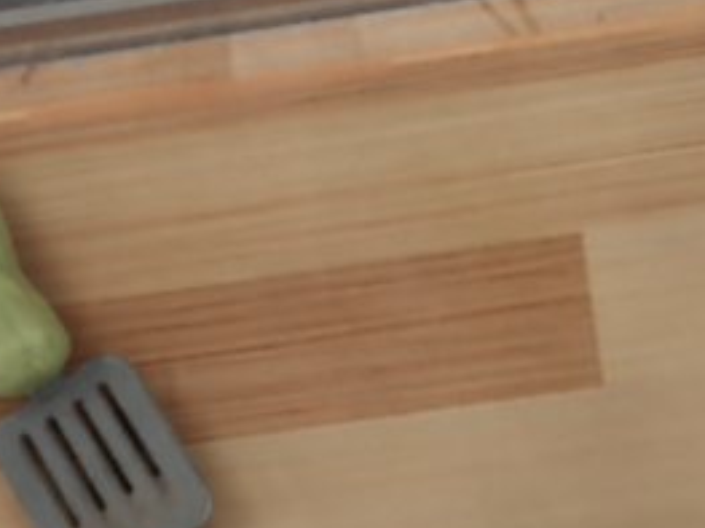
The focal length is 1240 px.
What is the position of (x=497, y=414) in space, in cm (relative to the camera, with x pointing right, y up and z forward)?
(2.9, -3.0, 24.6)

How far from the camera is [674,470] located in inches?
9.67

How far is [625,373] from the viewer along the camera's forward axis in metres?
0.246

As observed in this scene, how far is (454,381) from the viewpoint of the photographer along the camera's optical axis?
0.246m

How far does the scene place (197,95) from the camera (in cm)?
24.8

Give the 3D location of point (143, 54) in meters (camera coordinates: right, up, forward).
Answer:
(-0.042, 0.042, 0.248)

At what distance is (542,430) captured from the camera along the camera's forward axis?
0.807 feet

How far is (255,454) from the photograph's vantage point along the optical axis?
9.70 inches

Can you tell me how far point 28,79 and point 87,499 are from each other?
0.084 m

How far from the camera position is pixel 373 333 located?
0.247 metres

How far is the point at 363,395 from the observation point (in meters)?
0.246

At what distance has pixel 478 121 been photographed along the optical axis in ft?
0.810

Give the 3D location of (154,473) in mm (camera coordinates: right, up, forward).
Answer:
(-40, -42, 247)
